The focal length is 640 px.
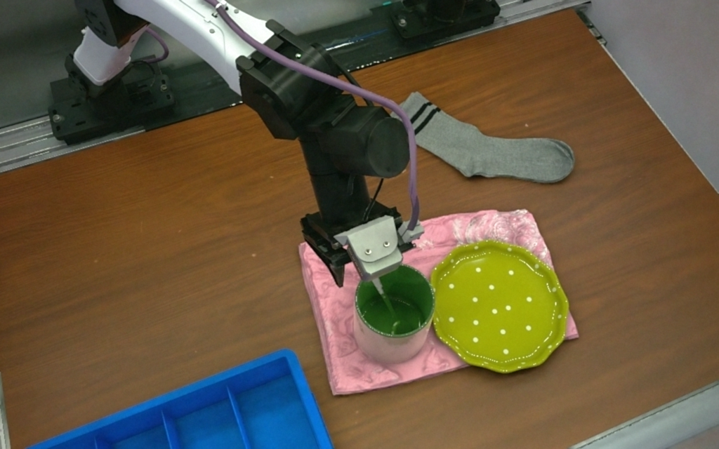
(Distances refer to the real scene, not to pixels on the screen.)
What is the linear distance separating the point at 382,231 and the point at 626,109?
0.698 metres

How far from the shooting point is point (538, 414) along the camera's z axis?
2.801 feet

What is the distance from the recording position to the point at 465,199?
1016 mm

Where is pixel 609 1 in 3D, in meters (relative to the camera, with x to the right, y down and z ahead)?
(0.466, -0.418, 1.195)

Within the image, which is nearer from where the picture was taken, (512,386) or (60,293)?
(512,386)

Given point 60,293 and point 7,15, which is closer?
point 60,293

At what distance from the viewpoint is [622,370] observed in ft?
2.902

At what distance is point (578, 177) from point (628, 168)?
0.285 feet

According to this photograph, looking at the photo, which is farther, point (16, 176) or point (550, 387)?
point (16, 176)

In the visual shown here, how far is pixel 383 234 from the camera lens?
61.0 centimetres

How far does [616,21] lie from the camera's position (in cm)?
119.3

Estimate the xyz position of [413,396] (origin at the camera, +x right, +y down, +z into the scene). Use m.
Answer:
(0.072, 0.232, 0.863)

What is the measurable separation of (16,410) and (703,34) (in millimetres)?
1150

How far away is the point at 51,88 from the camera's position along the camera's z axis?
107.8 cm

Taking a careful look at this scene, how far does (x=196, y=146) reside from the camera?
3.468 feet

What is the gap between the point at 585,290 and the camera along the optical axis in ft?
3.091

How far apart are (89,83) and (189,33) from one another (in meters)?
0.374

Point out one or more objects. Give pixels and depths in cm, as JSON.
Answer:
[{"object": "grey sock", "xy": [426, 126], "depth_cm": 107.9}, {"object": "spoon", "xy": [403, 325], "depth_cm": 87.2}, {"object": "yellow green plate", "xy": [491, 327], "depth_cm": 89.7}]
